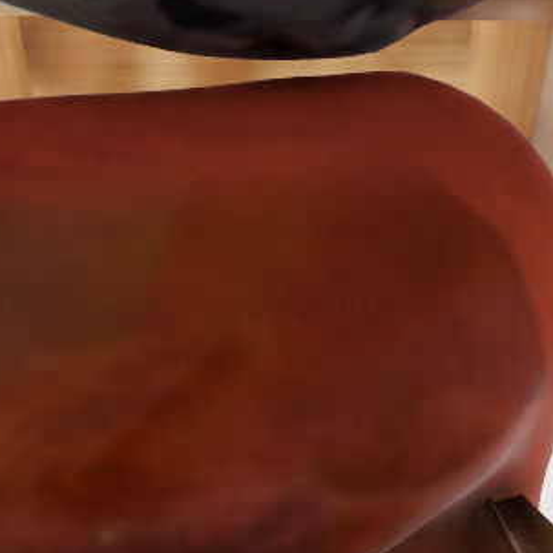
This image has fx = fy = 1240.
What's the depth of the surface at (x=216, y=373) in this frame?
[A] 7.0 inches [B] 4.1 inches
[B]
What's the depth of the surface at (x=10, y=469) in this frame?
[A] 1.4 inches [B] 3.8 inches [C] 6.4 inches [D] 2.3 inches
[B]
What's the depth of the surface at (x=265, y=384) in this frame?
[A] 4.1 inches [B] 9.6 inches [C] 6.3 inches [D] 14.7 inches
[A]
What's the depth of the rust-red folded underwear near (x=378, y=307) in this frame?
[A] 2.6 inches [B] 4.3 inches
[B]
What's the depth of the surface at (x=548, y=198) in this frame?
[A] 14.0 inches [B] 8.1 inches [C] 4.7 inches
[C]
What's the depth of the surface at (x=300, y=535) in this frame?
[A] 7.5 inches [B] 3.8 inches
[B]
